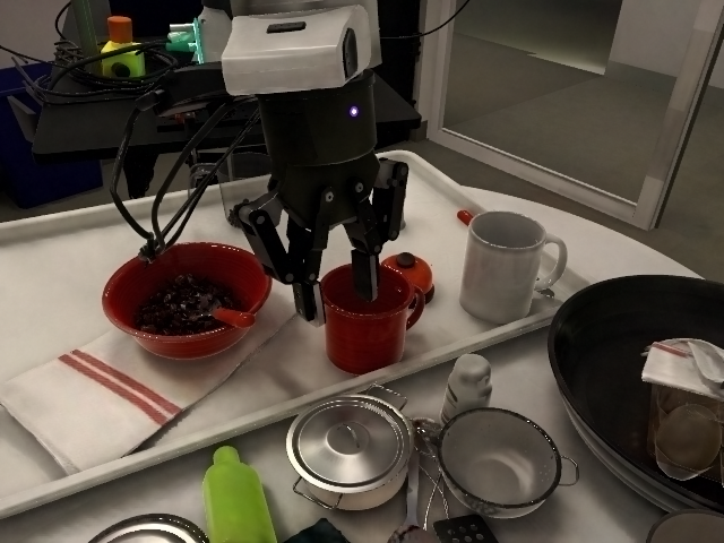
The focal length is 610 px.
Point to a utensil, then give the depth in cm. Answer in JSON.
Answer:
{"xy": [447, 526], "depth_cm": 46.4}

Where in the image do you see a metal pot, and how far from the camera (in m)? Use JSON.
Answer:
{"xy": [367, 503], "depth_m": 0.473}

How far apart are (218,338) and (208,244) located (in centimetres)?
14.1

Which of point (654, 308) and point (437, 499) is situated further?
point (654, 308)

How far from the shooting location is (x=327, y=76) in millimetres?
308

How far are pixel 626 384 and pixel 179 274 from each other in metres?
0.480

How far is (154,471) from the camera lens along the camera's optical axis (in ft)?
1.661

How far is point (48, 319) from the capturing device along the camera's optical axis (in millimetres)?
655

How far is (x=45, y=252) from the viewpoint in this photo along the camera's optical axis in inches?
29.96

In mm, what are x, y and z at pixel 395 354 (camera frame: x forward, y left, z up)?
(595, -32, -81)

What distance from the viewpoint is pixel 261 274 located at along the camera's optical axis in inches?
25.18

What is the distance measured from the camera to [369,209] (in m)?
0.435

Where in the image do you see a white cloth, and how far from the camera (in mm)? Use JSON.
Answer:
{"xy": [700, 364], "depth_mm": 490}

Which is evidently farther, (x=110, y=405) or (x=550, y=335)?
(x=550, y=335)

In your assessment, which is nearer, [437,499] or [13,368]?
[437,499]

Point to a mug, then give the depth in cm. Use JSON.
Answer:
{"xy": [502, 279], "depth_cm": 63.7}

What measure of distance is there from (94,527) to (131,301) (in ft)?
0.784

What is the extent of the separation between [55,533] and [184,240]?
412 mm

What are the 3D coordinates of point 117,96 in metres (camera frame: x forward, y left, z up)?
(1.070, 0.428, 0.305)

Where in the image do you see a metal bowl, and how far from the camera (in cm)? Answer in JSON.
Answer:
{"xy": [500, 442], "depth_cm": 52.2}

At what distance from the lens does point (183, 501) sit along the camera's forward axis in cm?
48.3

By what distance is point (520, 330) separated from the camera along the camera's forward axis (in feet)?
2.141
